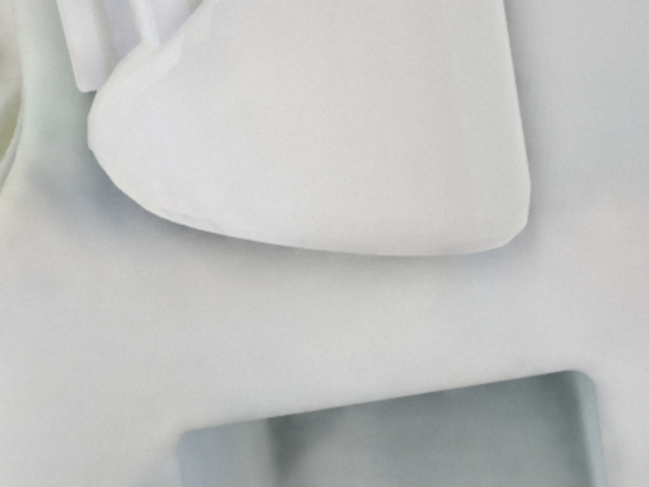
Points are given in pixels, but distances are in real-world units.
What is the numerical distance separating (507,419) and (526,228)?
0.050 m

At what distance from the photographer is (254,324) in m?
0.131

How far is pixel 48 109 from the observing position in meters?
0.127

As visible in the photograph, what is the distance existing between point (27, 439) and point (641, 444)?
4.8 centimetres

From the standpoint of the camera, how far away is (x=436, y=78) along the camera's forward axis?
10.7 centimetres

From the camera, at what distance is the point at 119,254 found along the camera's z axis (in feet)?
0.427

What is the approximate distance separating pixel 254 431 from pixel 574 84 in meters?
0.058

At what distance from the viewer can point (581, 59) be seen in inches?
4.84

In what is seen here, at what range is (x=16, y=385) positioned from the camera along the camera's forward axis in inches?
5.27

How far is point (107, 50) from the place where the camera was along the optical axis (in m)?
0.124

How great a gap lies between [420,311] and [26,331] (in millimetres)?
30

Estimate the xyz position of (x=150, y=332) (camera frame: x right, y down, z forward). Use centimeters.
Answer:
(-1.3, 0.7, 13.2)

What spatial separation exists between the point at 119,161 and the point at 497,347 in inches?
1.30

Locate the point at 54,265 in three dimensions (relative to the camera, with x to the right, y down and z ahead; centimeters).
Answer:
(-2.0, 0.2, 13.1)

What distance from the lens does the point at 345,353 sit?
0.430 feet

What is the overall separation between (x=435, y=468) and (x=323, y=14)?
0.264 feet

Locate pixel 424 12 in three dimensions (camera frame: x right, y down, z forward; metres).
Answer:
(0.006, -0.014, 0.106)

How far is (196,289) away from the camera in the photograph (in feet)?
0.428
